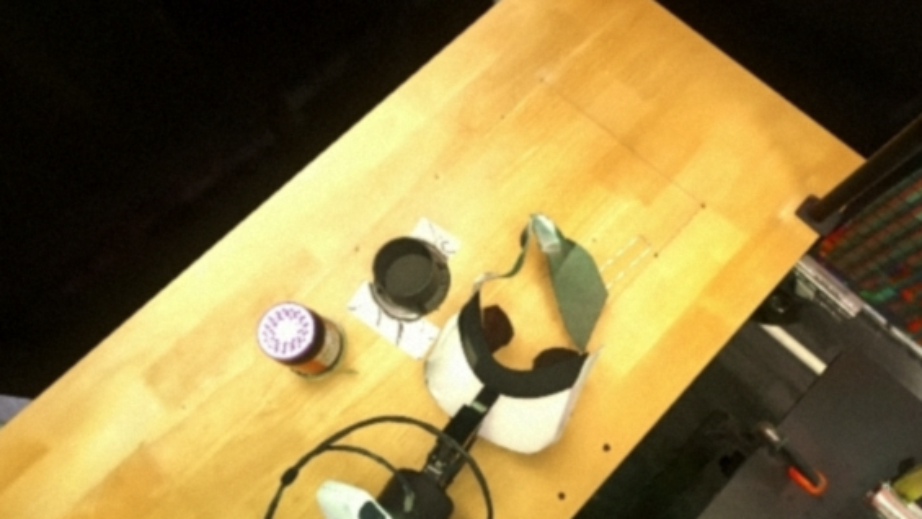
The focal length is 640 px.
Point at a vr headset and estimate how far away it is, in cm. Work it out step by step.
Pixel: (527, 408)
Edge pixels: (470, 297), (588, 375)
Size in pixels = √((588 − 470)² + (375 − 297)²) = 141 px
True size ≈ 16.7 cm
Depth = focal length × true size ÷ size in pixels = 640 × 16.7 ÷ 141 = 75.8 cm
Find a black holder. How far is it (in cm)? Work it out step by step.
Pixel: (398, 309)
Edge pixels: (381, 334), (446, 231)
Size in pixels = √((446 − 381)² + (334 − 231)²) = 122 px
True size ≈ 16.6 cm
Depth = focal length × true size ÷ size in pixels = 640 × 16.6 ÷ 122 = 87.1 cm
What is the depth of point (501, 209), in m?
0.91
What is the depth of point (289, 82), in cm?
123.5
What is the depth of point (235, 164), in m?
1.19
